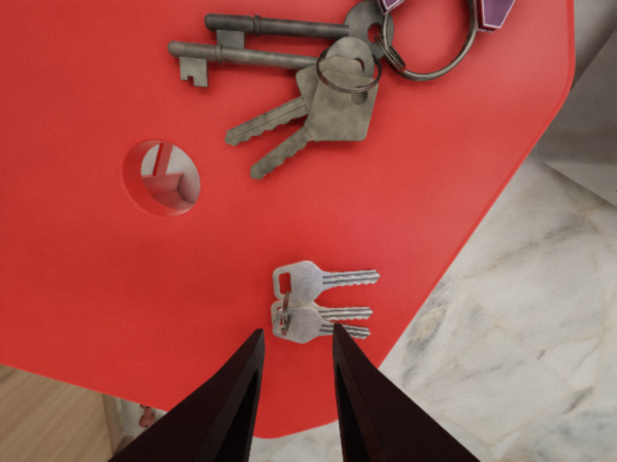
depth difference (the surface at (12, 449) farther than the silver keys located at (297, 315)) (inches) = 11.6
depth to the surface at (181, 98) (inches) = 3.7
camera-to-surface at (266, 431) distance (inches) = 6.0
